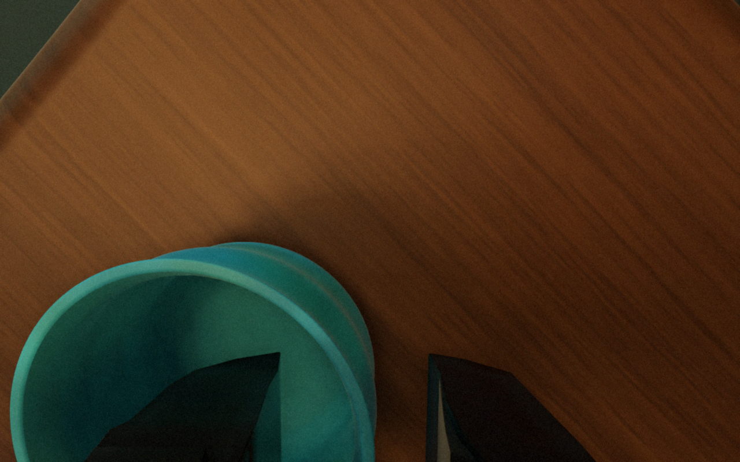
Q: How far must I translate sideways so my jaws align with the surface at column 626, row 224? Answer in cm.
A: right by 4.8
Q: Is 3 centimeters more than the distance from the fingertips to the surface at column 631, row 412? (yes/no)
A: no
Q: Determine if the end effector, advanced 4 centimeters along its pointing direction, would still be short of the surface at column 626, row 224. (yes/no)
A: no
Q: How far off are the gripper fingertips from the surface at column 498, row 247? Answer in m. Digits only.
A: 0.044
